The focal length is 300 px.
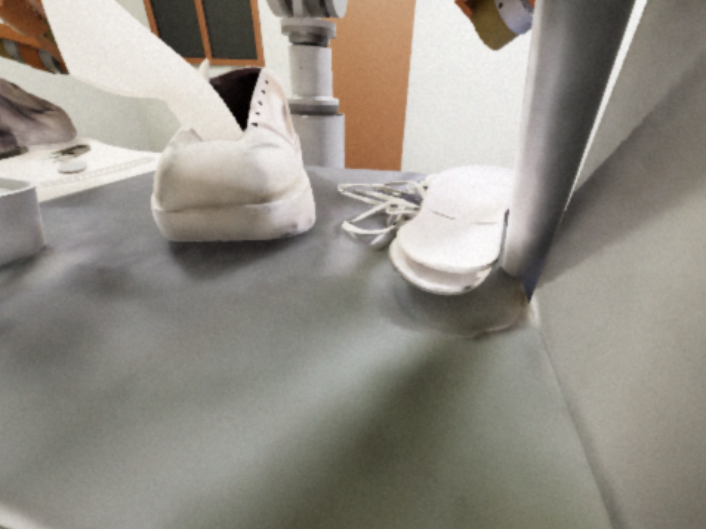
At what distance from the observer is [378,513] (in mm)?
81

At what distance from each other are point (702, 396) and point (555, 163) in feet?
0.28

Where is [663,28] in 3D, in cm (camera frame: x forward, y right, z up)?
(8.8, 9.8, 7.4)

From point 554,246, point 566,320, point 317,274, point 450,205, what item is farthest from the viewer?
point 450,205

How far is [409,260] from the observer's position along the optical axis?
6.75 inches

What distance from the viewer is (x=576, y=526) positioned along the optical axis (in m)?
0.08

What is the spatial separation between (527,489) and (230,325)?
5.09 inches

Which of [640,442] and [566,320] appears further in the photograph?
[566,320]

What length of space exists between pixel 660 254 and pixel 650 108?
0.05 m

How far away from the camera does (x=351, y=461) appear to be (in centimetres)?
9.3

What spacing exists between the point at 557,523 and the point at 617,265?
77 mm

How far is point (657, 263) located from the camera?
7.6 centimetres

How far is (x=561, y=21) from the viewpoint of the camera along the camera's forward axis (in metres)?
0.08

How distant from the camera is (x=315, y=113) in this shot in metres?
0.73

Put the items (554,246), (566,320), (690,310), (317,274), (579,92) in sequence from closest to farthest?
(690,310)
(579,92)
(566,320)
(554,246)
(317,274)

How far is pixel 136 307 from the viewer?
157 millimetres

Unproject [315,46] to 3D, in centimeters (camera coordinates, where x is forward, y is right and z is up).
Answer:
(67.8, -7.7, 48.2)

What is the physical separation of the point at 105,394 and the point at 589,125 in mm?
195

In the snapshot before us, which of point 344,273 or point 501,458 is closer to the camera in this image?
point 501,458

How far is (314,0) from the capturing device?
634 mm

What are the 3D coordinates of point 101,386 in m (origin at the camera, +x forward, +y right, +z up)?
(0.118, -0.092, -0.045)

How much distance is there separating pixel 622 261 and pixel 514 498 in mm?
79

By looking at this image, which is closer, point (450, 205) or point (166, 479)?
point (166, 479)
